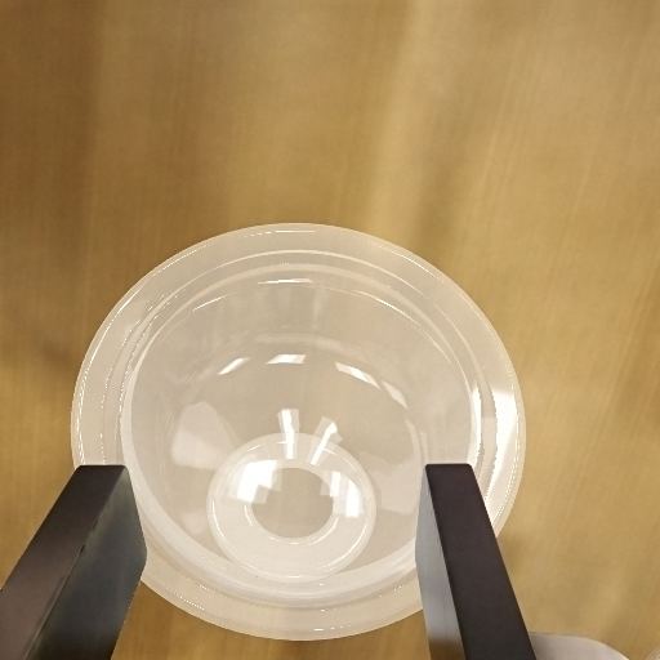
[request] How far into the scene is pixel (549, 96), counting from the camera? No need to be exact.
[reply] approx. 0.10 meters
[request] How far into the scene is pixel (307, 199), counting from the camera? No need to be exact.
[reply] approx. 0.11 meters
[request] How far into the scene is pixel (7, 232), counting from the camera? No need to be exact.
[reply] approx. 0.11 meters
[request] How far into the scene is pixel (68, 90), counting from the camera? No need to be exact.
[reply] approx. 0.10 meters
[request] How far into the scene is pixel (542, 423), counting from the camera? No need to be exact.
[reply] approx. 0.12 meters
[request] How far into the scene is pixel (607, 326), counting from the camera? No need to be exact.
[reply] approx. 0.11 meters
